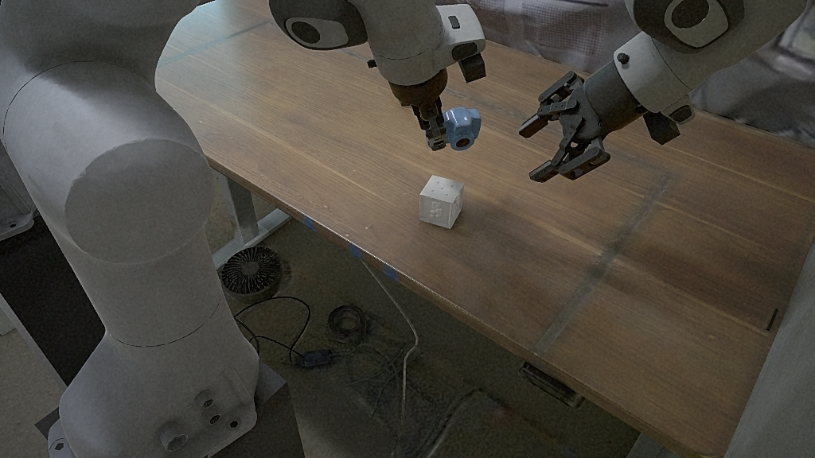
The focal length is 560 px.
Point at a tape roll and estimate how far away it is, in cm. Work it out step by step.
Pixel: (358, 333)
Endpoints: (327, 323), (365, 323)
Size in the image = 365 - 327 = 38 px
Actual size ≈ 11.9 cm
Distance = focal length × actual size / size in the image = 560 × 11.9 / 38 = 175.4 cm
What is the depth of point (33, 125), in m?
0.351
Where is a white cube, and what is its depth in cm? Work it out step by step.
Pixel: (439, 192)
Endpoints: (434, 224), (446, 178)
Size in the image = √((446 - 434)² + (224 - 178)²) = 48 px
Actual size ≈ 7.3 cm
Distance = focal length × actual size / size in the image = 560 × 7.3 / 48 = 85.2 cm
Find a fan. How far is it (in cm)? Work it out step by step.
Pixel: (236, 281)
Endpoints: (223, 286), (283, 263)
Size in the image = √((283 - 223)² + (286 - 263)²) = 64 px
Actual size ≈ 20.6 cm
Distance = focal length × actual size / size in the image = 560 × 20.6 / 64 = 180.2 cm
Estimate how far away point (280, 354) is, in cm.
173.2
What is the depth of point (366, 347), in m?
1.754
